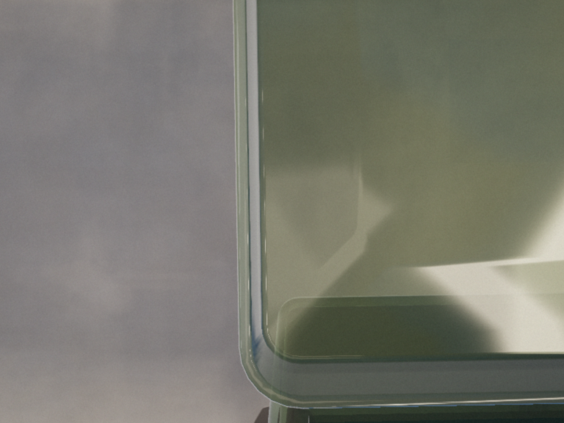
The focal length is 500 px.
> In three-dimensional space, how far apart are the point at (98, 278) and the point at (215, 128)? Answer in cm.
about 4.4 cm
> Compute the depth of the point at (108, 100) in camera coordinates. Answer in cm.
about 9.9 cm
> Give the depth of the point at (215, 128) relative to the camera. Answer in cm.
about 10.1 cm
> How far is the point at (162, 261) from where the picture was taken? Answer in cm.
about 11.1 cm
